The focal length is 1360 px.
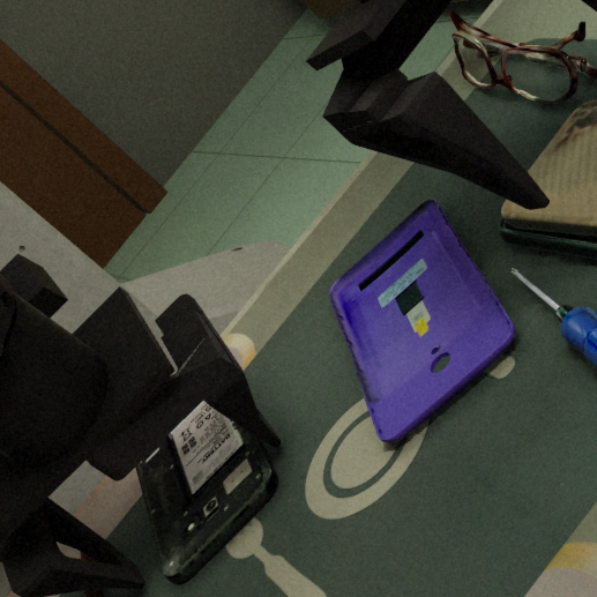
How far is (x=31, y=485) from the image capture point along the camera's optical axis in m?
0.563

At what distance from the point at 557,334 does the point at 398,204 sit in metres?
0.193

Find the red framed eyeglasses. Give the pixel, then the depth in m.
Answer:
(545, 65), 0.661 m

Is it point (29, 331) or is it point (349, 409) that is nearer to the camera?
point (29, 331)

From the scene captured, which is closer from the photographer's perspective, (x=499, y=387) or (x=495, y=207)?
(x=499, y=387)

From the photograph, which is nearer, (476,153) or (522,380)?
(476,153)

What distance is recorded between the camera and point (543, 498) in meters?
0.488

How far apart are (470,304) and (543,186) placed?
0.061 metres

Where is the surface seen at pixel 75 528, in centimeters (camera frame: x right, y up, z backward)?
(-10.3, -10.6, -63.2)

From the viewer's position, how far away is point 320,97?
99.85 inches

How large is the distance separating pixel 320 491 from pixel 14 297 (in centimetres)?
15.7

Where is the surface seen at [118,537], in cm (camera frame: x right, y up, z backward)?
(-9.2, -12.3, -70.1)

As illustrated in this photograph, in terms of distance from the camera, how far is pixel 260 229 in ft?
7.643

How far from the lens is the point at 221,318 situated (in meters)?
1.167

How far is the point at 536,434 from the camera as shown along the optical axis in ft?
1.687

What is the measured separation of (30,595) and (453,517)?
18.9 cm

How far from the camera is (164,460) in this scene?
2.305 ft

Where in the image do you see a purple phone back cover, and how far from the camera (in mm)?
[388,318], 645 mm

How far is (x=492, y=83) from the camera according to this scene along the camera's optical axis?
71.3 centimetres
